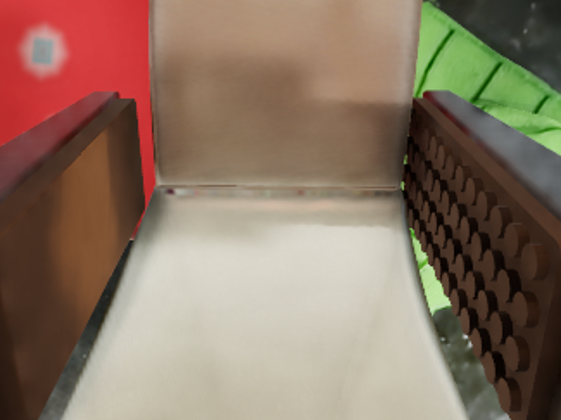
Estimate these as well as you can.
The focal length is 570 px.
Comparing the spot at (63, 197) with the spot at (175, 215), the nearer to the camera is the spot at (63, 197).
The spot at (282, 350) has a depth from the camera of 11.0 centimetres.
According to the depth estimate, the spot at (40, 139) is 6.9 centimetres from the camera.
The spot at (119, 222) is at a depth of 8.5 centimetres.
